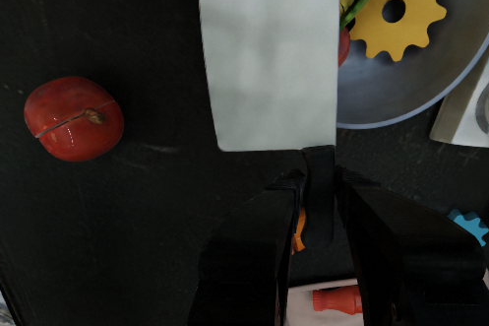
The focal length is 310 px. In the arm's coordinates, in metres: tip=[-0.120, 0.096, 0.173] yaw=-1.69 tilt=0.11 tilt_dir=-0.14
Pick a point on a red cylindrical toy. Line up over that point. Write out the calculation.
Red cylindrical toy: at (335, 299)
Spot straight below the gripper: (311, 115)
Error right in the picture ≈ 0.026 m
Error up in the picture ≈ -0.175 m
Picture right, in the arm's axes = (cos(yaw), sin(yaw)) = (cos(-1.69), sin(-1.69)) = (-0.119, -0.993)
Picture up, in the arm's axes = (-sin(yaw), cos(yaw)) = (0.993, -0.119)
Move = error right × picture right + error up × picture up = 0.026 × (-0.119, -0.993) + (-0.175) × (0.993, -0.119) = (-0.177, -0.005) m
New position = tip + move = (-0.120, 0.096) + (-0.177, -0.005) = (-0.297, 0.091) m
Length of the move = √((-0.177)² + (-0.005)²) = 0.177 m
Lined up to begin with (within 0.02 m)? 0.177 ≥ 0.02, so no
